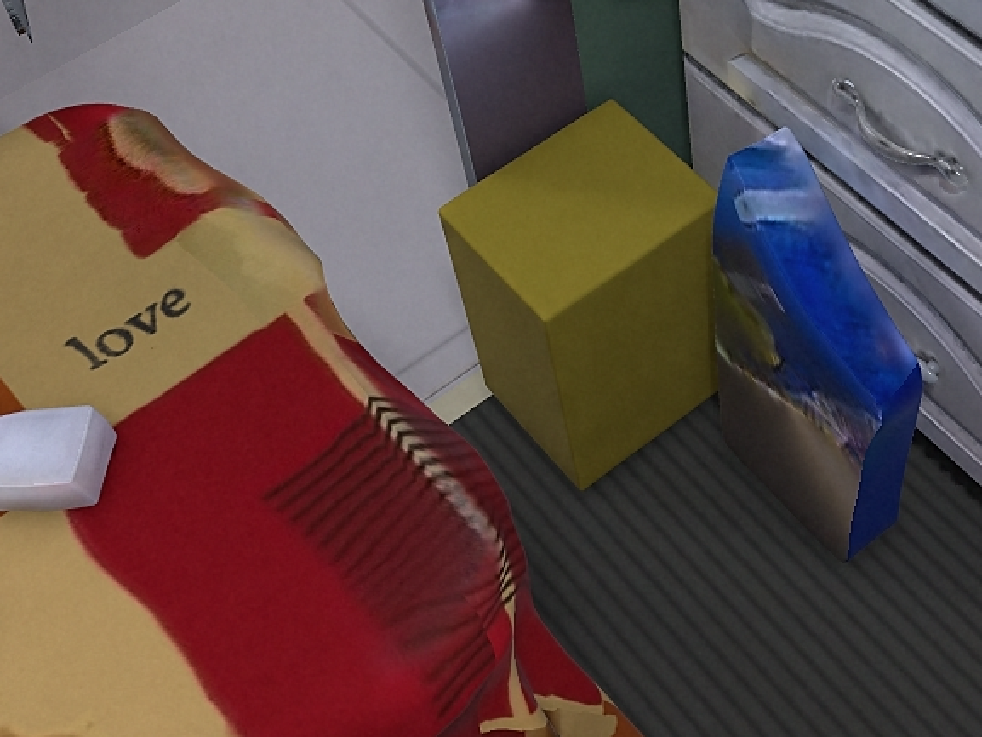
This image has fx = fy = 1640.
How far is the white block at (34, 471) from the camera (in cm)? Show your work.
True span ≈ 4.7 cm
Endpoints: (30, 410), (38, 510)
Span in pixels = √((38 - 30)² + (510 - 410)²) = 100 px
Distance from the camera = focal length × true span / span in pixels = 1640 × 4.7 / 100 = 77.1 cm
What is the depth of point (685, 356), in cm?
132.0
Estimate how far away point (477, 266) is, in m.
1.228
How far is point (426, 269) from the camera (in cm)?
151.5
